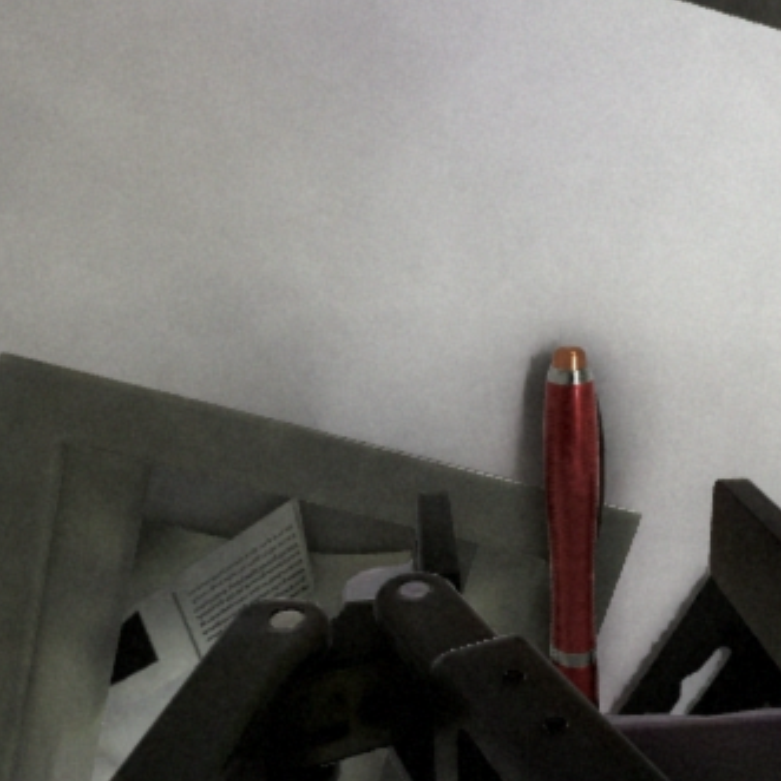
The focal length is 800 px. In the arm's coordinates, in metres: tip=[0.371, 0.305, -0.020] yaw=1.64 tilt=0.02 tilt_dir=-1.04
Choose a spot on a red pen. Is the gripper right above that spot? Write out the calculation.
Red pen: at (574, 513)
Going straight down, the gripper lands at: (559, 478)
Gap right in the picture ≈ 0.003 m
Gap up in the picture ≈ -0.009 m
Picture right, in the arm's axes = (cos(yaw), sin(yaw)) = (cos(1.64), sin(1.64)) = (-0.069, 0.998)
Picture up, in the arm's axes = (-sin(yaw), cos(yaw)) = (-0.998, -0.069)
Move = gap right · picture right + gap up · picture up = 0.003 · (-0.069, 0.998) + (-0.009) · (-0.998, -0.069) = (0.009, 0.004) m
Goal = tip + move = (0.371, 0.305) + (0.009, 0.004) = (0.380, 0.309) m
Length of the move = √(0.009² + 0.004²) = 0.010 m
Lined up (within 0.02 m)? 0.010 < 0.02, so yes
